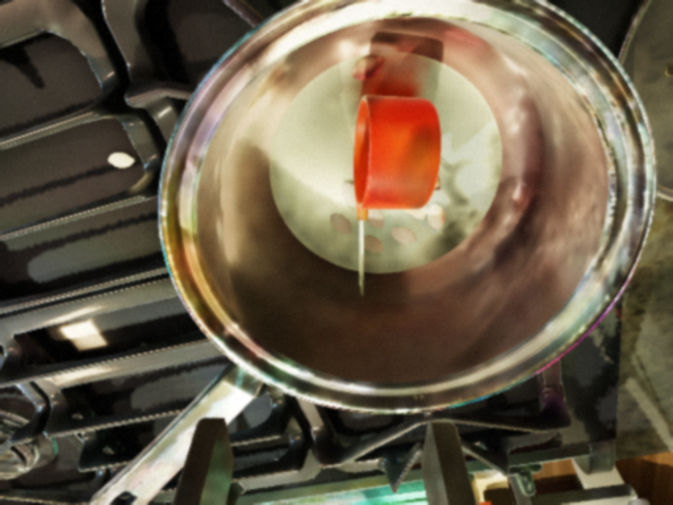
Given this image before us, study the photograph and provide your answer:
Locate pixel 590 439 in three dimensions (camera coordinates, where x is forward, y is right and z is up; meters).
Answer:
(0.450, 0.262, -0.193)

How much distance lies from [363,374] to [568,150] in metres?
0.140

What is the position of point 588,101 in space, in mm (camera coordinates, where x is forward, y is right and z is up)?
(144, 83, 50)

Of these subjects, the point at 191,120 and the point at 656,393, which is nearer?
the point at 191,120

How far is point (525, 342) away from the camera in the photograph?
20.0 cm

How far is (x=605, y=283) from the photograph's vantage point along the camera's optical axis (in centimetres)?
17.8

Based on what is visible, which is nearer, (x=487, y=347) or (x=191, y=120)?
(x=191, y=120)

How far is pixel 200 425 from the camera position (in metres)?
0.107

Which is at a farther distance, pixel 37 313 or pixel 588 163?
pixel 37 313

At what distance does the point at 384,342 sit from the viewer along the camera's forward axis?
0.241 meters

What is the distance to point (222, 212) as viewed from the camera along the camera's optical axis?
0.208m

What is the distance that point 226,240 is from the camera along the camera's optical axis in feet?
0.691

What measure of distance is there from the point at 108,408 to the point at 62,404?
54 mm

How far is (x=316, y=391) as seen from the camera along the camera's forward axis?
21.2 cm

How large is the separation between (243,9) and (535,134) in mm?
152

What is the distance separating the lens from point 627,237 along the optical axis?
6.54 inches

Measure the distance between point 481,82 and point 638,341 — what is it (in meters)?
0.304
